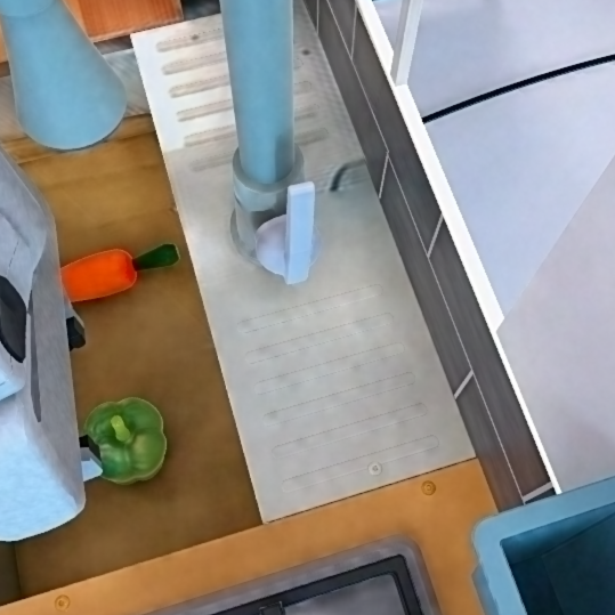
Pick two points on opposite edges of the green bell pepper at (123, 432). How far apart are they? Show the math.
Actual span ≈ 5.2 cm
Endpoints: (116, 402), (136, 481)
Span in the image = √((136 − 116)² + (481 − 402)²) = 81 px
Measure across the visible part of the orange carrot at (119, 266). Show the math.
Actual span ≈ 2.7 cm
Endpoints: (114, 249), (127, 288)
Span in the image = √((127 − 114)² + (288 − 249)²) = 41 px
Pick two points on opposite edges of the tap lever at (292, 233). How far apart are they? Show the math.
Actual span ≈ 3.3 cm
Endpoints: (254, 238), (318, 230)
Span in the image = √((318 − 254)² + (238 − 230)²) = 64 px
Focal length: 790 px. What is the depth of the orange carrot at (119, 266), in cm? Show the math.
Depth = focal length × actual span / span in the image = 790 × 2.7 / 41 = 52.0 cm
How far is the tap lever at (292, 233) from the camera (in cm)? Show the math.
Depth = focal length × actual span / span in the image = 790 × 3.3 / 64 = 40.7 cm
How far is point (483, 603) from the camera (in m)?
0.33
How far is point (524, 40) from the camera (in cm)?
118.1
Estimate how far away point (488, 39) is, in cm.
118.0
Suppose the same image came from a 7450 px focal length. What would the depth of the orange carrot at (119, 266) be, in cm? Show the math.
Depth = focal length × actual span / span in the image = 7450 × 2.7 / 41 = 490.6 cm
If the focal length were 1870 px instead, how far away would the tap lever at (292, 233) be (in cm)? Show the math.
Depth = focal length × actual span / span in the image = 1870 × 3.3 / 64 = 96.4 cm
